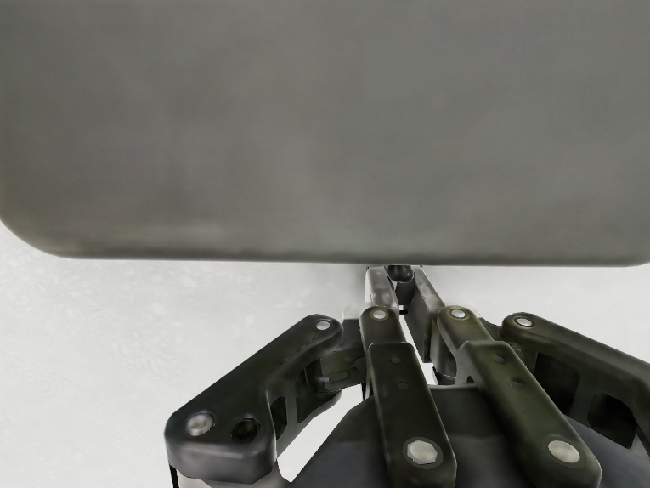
I'd like to know which is nearer the camera: the point at (347, 329) or the point at (630, 461). Reply in plain English.
the point at (630, 461)
Please determine how far apart the point at (524, 274) and the point at (170, 235) are. Reply in plain English.
0.157 metres
What's the camera depth reading for the point at (170, 235)? Reply in plain English.
It's roughly 0.118 metres from the lens.
